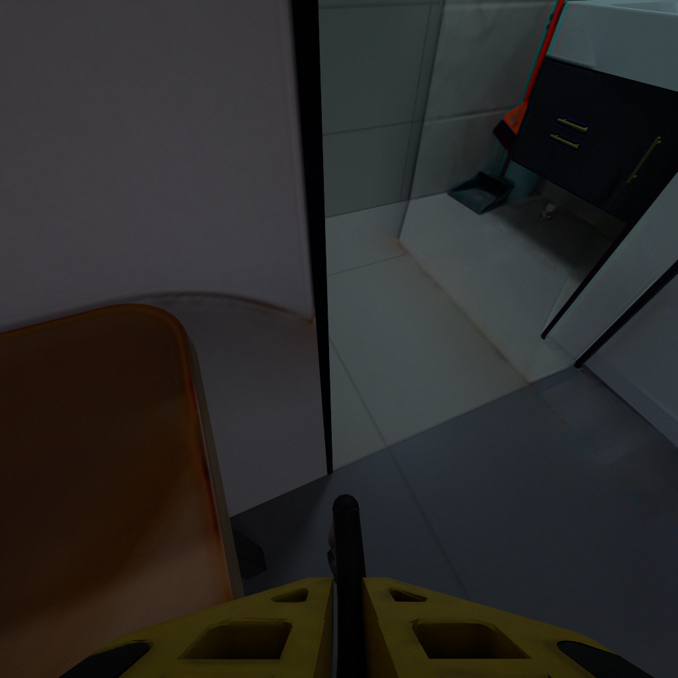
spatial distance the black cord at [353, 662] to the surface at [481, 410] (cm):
109.2
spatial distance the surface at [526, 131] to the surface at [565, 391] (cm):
113.9
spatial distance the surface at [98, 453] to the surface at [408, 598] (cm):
21.2
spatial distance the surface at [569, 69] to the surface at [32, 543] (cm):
181.2
